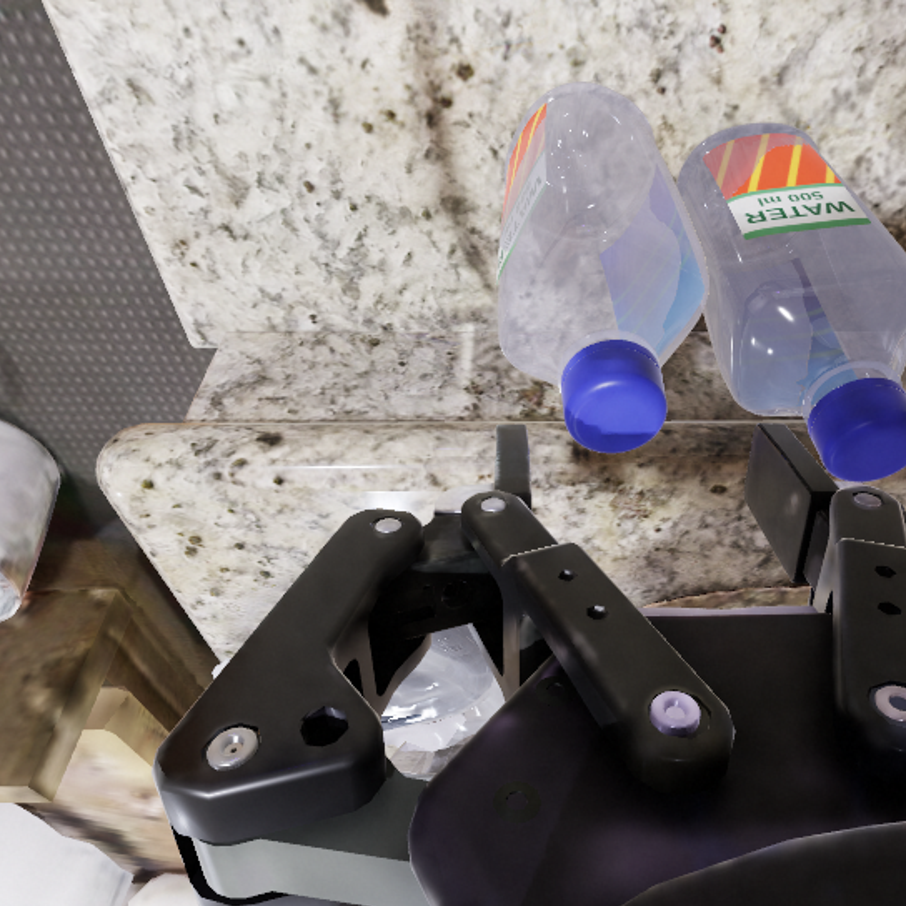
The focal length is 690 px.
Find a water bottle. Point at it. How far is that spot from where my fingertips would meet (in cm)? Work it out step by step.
Where the fingertips would meet: at (634, 453), depth ≈ 17.3 cm
Water bottle: at (577, 205), depth ≈ 21.1 cm
Forward = object depth - fingertip depth = 21.1 - 17.3 = 3.8 cm
Right of the fingertips ≈ -1.3 cm
Down from the fingertips ≈ -7.8 cm
Straight-line distance = √(forward² + right² + down²) = √(3.8² + (-1.3)² + (-7.8)²) = 8.8 cm
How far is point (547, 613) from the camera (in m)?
0.090
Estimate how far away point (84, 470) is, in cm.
167.3
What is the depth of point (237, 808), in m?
0.072
